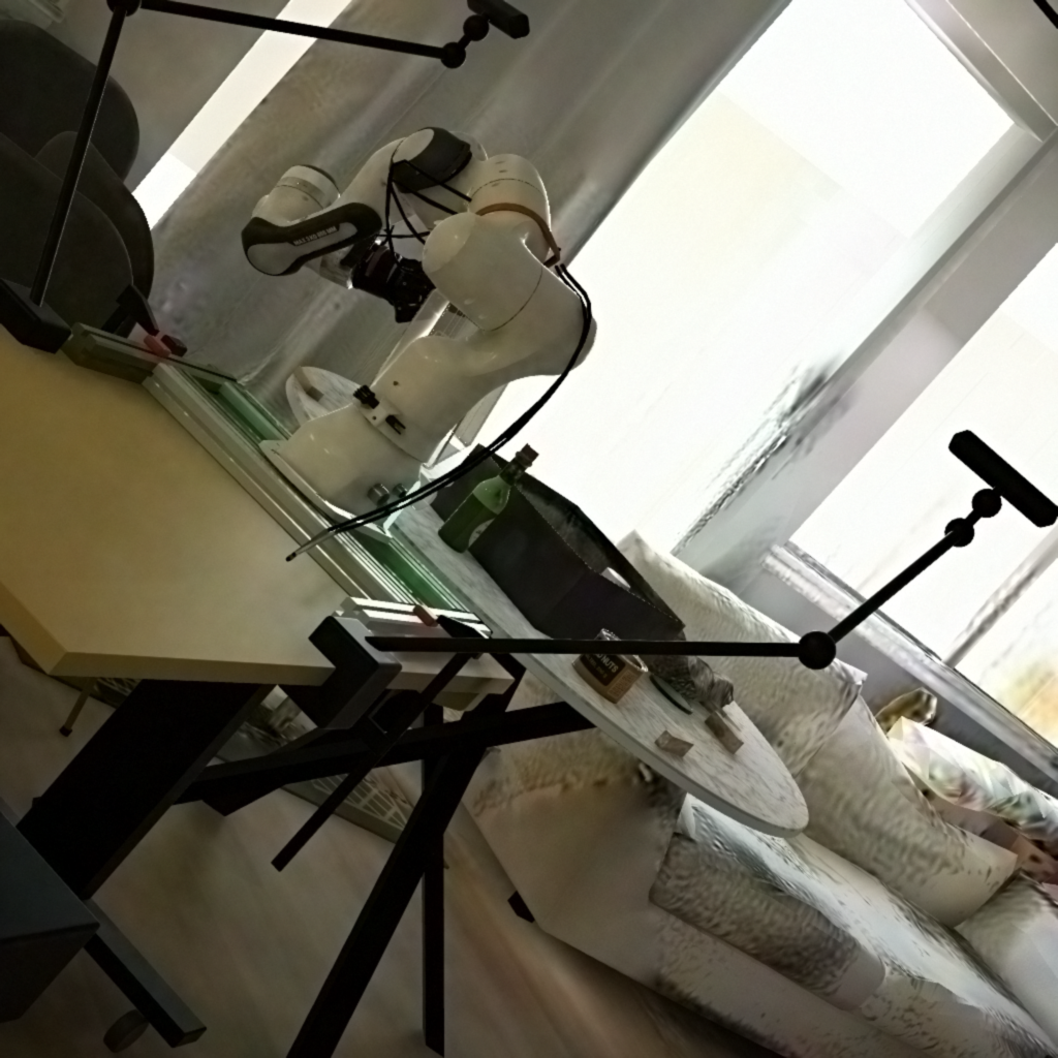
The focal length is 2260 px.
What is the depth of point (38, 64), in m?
4.068
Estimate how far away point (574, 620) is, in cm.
316.2
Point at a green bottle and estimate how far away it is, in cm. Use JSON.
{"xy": [492, 501], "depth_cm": 314.6}
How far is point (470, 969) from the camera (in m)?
4.216
